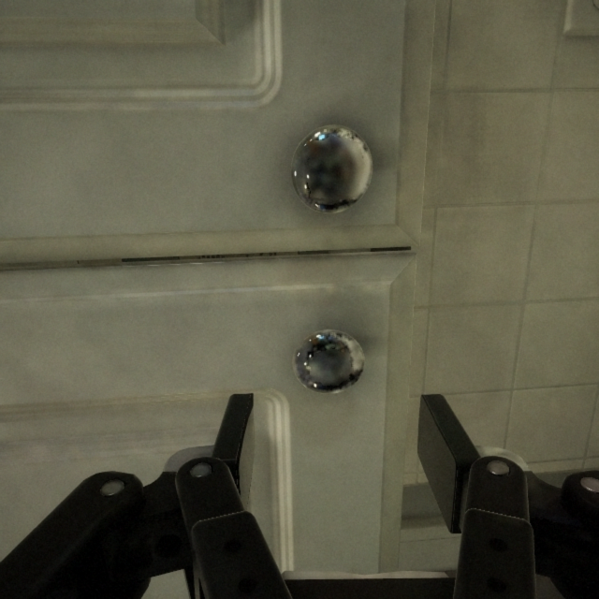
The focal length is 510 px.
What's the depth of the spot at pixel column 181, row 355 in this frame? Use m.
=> 0.222 metres
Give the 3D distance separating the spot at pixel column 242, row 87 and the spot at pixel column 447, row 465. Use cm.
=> 15.0 centimetres
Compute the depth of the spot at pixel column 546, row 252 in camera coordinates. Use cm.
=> 55.7 centimetres
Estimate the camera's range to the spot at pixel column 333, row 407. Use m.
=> 0.239 metres
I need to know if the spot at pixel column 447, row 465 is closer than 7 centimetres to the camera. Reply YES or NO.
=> NO
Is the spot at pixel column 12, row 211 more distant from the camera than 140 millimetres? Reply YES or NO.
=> YES
